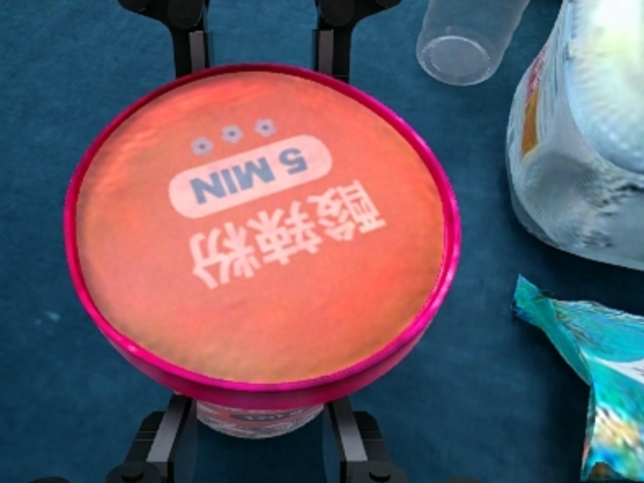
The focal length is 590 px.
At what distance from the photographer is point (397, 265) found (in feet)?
0.57

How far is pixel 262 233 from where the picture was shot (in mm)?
176

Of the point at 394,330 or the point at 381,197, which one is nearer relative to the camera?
the point at 394,330

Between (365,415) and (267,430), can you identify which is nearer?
(365,415)

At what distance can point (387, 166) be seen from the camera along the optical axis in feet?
0.64

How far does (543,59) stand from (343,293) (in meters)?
0.22

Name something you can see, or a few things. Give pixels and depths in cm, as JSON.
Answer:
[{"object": "clear bottle", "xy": [470, 52], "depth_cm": 37.1}, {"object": "white container", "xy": [578, 114], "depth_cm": 25.8}]

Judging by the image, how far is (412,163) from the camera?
7.68 inches

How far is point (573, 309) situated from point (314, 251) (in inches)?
5.39

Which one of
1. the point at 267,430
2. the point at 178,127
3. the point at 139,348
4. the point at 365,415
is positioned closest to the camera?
the point at 139,348

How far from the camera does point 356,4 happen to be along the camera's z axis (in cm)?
21.8

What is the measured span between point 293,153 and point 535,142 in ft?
0.52

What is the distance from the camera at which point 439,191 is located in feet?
0.62

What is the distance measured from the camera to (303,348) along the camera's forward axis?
158 mm

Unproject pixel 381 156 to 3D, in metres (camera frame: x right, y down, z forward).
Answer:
(0.019, -0.028, 0.195)

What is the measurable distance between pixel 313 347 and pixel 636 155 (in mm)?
165

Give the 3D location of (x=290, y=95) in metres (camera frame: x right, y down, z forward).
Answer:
(-0.011, -0.051, 0.207)

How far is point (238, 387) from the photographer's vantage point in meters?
0.14
